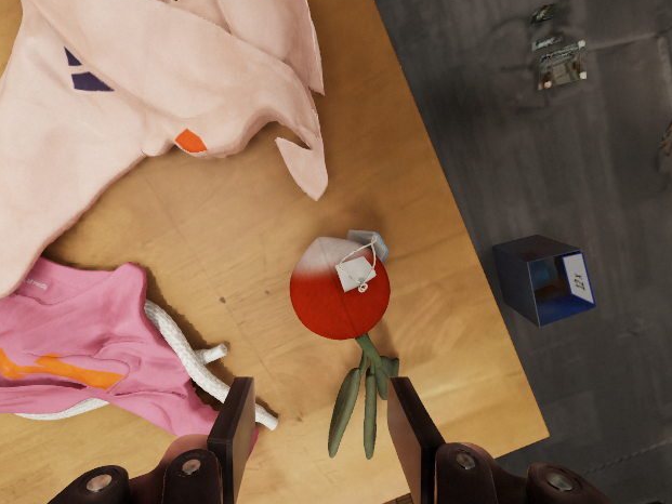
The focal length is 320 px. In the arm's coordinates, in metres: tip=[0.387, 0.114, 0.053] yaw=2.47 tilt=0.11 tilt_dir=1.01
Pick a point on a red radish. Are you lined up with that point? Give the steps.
Red radish: at (340, 306)
Going straight down, the gripper lands at: (315, 293)
Error right in the image ≈ 0.017 m
Error up in the image ≈ -0.007 m
Image right, in the arm's axes = (cos(yaw), sin(yaw)) = (cos(2.47), sin(2.47)) = (-0.783, 0.622)
Image up, in the arm's axes = (-sin(yaw), cos(yaw)) = (-0.622, -0.783)
Move = error right · image right + error up · image up = 0.017 · (-0.783, 0.622) + (-0.007) · (-0.622, -0.783) = (-0.009, 0.016) m
New position = tip + move = (0.387, 0.114) + (-0.009, 0.016) = (0.378, 0.130) m
Length of the move = √((-0.009)² + 0.016²) = 0.018 m
Lined up (within 0.02 m)? 0.018 < 0.02, so yes
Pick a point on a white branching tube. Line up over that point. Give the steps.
White branching tube: at (201, 357)
Going straight down, the gripper lands at: (315, 293)
Error right in the image ≈ -0.103 m
Error up in the image ≈ -0.087 m
Image right, in the arm's axes = (cos(yaw), sin(yaw)) = (cos(2.47), sin(2.47)) = (-0.783, 0.622)
Image up, in the arm's axes = (-sin(yaw), cos(yaw)) = (-0.622, -0.783)
Move = error right · image right + error up · image up = -0.103 · (-0.783, 0.622) + (-0.087) · (-0.622, -0.783) = (0.135, 0.004) m
New position = tip + move = (0.387, 0.114) + (0.135, 0.004) = (0.522, 0.118) m
Length of the move = √(0.135² + 0.004²) = 0.135 m
Lined up to begin with (within 0.02 m)? 0.135 ≥ 0.02, so no
